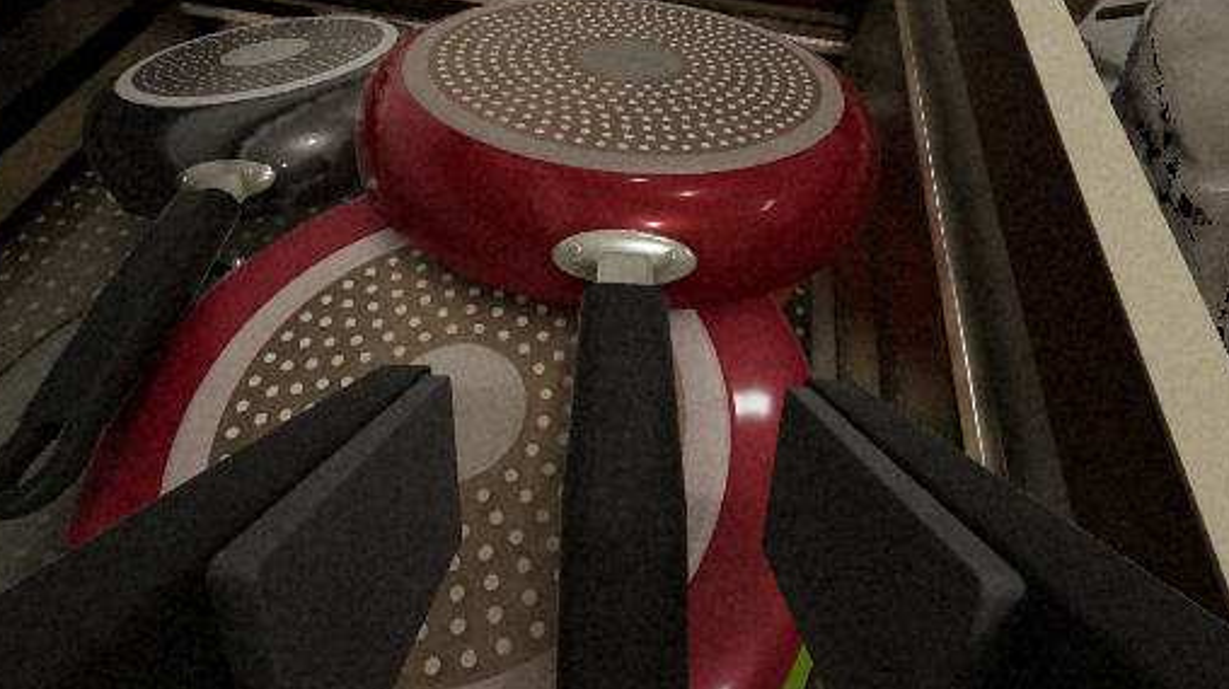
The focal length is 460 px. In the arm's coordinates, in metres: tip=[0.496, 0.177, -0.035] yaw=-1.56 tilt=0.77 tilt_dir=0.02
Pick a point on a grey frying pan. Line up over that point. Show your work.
Grey frying pan: pixel (291, 119)
Where the gripper would land: (612, 502)
Gap right in the picture ≈ -0.173 m
Gap up in the picture ≈ 0.201 m
Picture right, in the arm's axes = (cos(yaw), sin(yaw)) = (cos(-1.56), sin(-1.56)) = (0.011, -1.000)
Picture up, in the arm's axes = (-sin(yaw), cos(yaw)) = (1.000, 0.011)
Move = gap right · picture right + gap up · picture up = -0.173 · (0.011, -1.000) + 0.201 · (1.000, 0.011) = (0.199, 0.175) m
Target = tip + move = (0.496, 0.177) + (0.199, 0.175) = (0.695, 0.352) m
Distance to move = √(0.199² + 0.175²) = 0.265 m
Already lined up (within 0.02 m)? 0.265 ≥ 0.02, so no
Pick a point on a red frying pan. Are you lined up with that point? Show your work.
Red frying pan: pixel (654, 100)
Where the gripper would land: (612, 502)
Gap right in the picture ≈ 0.013 m
Gap up in the picture ≈ 0.172 m
Picture right, in the arm's axes = (cos(yaw), sin(yaw)) = (cos(-1.56), sin(-1.56)) = (0.011, -1.000)
Picture up, in the arm's axes = (-sin(yaw), cos(yaw)) = (1.000, 0.011)
Move = gap right · picture right + gap up · picture up = 0.013 · (0.011, -1.000) + 0.172 · (1.000, 0.011) = (0.172, -0.011) m
Target = tip + move = (0.496, 0.177) + (0.172, -0.011) = (0.668, 0.166) m
Distance to move = √(0.172² + (-0.011)²) = 0.172 m
Lined up (within 0.02 m)? 0.172 ≥ 0.02, so no
